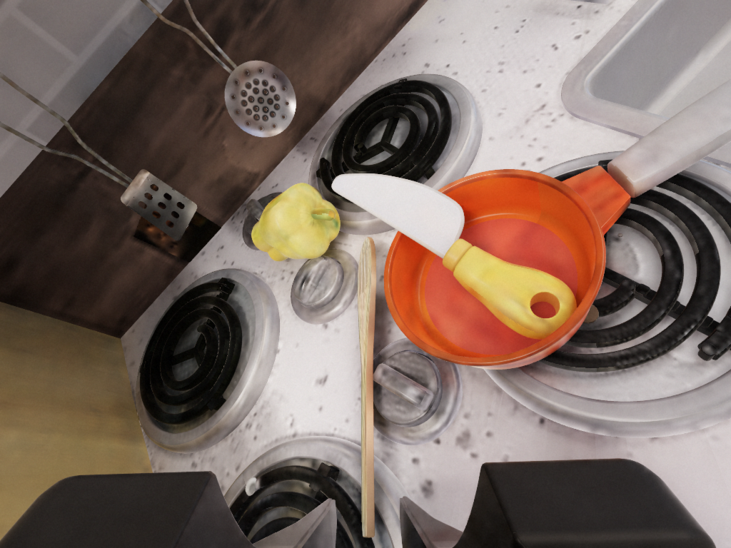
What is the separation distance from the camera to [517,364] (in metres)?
0.157

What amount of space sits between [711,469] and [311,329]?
0.652ft

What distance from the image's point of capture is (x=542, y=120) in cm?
23.6

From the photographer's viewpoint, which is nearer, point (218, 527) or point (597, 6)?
point (218, 527)

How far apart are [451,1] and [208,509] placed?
0.396 metres

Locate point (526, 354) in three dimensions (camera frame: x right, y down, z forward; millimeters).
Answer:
(57, 29, 139)

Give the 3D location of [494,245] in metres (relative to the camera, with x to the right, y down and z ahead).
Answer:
(0.063, -0.014, 0.191)

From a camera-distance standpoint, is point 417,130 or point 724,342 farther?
point 417,130

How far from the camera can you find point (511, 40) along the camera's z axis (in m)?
0.277

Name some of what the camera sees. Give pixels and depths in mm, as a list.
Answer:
- wooden utensil (366, 473): 175 mm
- turner (145, 178): 255 mm
- yellow bell pepper (292, 213): 239 mm
- stove knob (398, 395): 186 mm
- toy utensil (402, 210): 191 mm

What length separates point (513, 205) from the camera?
19.1 centimetres

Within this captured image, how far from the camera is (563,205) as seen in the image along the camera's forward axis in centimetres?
16.5

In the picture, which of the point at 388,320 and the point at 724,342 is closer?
the point at 724,342

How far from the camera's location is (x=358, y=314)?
242mm

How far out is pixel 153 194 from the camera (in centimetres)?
25.9

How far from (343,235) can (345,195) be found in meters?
0.075

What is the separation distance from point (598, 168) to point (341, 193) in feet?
0.381

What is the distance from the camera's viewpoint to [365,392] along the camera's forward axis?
194 millimetres
